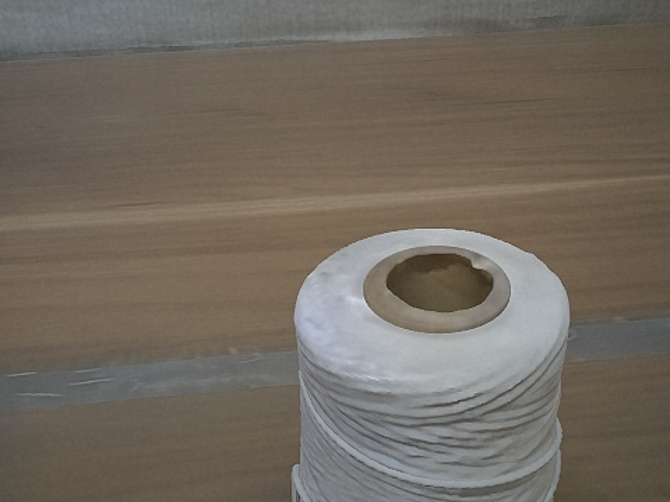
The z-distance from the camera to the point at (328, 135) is 0.44 meters.
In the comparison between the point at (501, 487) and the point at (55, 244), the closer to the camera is the point at (501, 487).
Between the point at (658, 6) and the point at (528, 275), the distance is 0.42 meters.
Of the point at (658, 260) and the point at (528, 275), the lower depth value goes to the point at (528, 275).
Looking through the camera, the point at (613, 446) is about 0.27 meters away.
